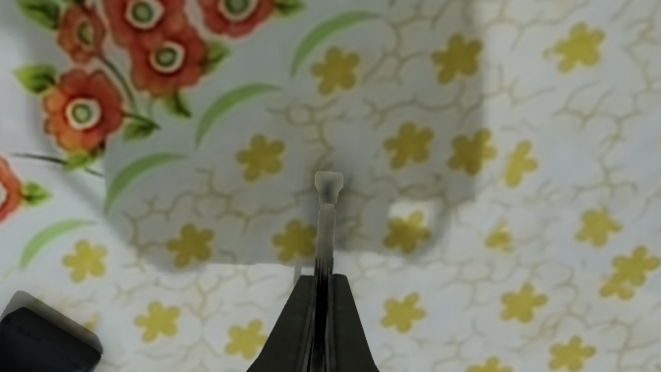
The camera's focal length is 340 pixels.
**Question:** Checking: how far is point (248, 163) from my camera right now?
**Answer:** 12.8 cm

**Question:** What's the as-the-crow-flies distance from point (219, 216) to point (248, 163)?
**Answer:** 2.3 cm

**Question:** What's the z-distance of point (219, 216) from the camera?
**Answer:** 13.1 cm

**Question:** What is the depth value of point (345, 236)?
**Answer:** 13.2 cm

**Question:** Let me know the depth of point (533, 107).
**Answer:** 12.7 cm

**Question:** How far does point (444, 74) sit from point (297, 93)?
**Answer:** 5.4 cm

